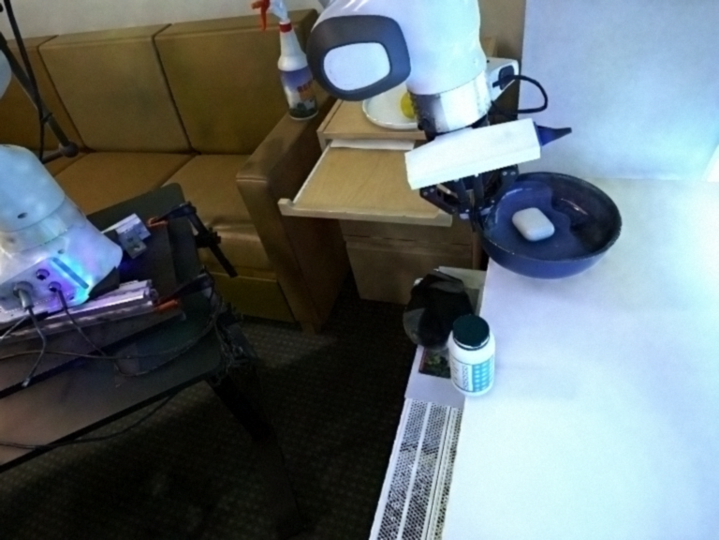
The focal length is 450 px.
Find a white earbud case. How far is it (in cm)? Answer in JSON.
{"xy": [531, 230], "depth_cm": 63.6}
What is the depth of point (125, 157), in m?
1.893
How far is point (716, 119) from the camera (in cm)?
65.6
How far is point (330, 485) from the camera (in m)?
1.268
